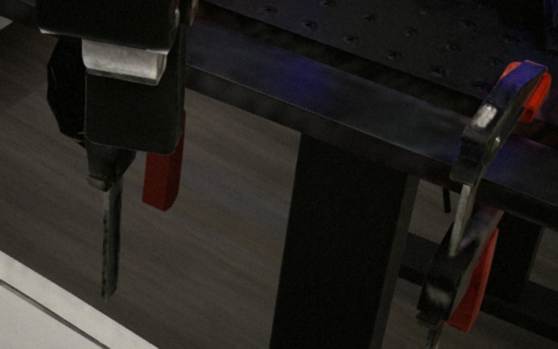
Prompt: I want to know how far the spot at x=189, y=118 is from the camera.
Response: 2.27 meters.

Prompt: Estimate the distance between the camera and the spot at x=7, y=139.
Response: 2.18 meters.

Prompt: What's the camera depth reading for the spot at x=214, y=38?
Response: 0.76 meters.

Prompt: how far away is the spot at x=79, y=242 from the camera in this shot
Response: 2.03 meters.

